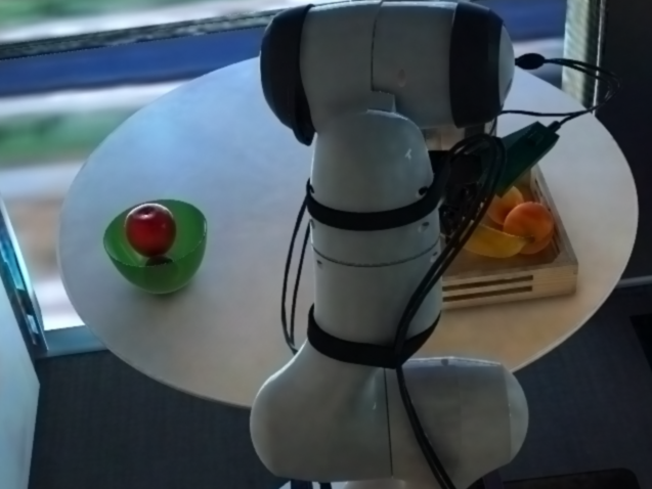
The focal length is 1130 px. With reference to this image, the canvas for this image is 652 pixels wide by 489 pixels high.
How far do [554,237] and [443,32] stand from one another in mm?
796

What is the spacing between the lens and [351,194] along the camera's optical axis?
2.943ft

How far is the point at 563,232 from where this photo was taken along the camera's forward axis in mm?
1611

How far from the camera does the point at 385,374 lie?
103.0 cm

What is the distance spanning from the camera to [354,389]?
97.4cm

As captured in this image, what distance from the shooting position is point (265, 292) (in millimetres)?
1650

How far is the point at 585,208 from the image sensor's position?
5.686 feet

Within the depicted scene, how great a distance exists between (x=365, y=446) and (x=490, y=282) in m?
0.617

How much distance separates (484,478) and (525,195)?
0.527 metres

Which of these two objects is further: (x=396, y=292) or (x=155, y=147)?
(x=155, y=147)

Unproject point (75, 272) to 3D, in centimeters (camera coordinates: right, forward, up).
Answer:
(-38.4, 171.7, -4.3)

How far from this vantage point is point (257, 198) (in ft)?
5.961

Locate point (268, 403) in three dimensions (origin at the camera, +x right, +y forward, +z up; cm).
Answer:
(-5.2, 102.0, -14.4)

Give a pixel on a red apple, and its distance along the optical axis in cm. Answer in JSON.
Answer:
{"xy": [154, 231], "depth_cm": 163.6}

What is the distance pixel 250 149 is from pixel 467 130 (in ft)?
2.208

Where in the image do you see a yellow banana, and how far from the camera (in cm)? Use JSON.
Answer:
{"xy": [496, 239], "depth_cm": 156.2}

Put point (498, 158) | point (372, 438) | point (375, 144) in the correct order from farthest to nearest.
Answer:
1. point (498, 158)
2. point (372, 438)
3. point (375, 144)

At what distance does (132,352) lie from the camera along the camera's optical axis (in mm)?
1578

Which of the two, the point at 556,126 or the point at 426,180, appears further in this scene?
the point at 556,126
